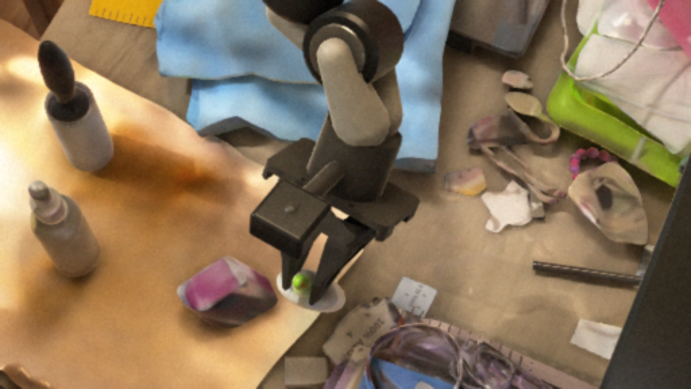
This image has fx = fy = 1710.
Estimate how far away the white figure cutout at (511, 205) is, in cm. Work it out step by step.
Physical span ≈ 3.4 cm
Opposite edges: (488, 209), (528, 203)
Span in pixels = √((528 − 488)² + (209 − 203)²) = 40 px
Depth = focal length × physical span ÷ span in pixels = 1710 × 3.4 ÷ 40 = 145.3 cm
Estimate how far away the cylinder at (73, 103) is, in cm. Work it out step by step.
Physical span ≈ 4.0 cm
Opposite edges: (47, 116), (92, 95)
Span in pixels = √((92 − 47)² + (116 − 95)²) = 50 px
Depth = focal length × physical span ÷ span in pixels = 1710 × 4.0 ÷ 50 = 136.8 cm
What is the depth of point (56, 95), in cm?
134.1
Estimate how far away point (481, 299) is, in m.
1.398
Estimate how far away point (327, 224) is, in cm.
116.4
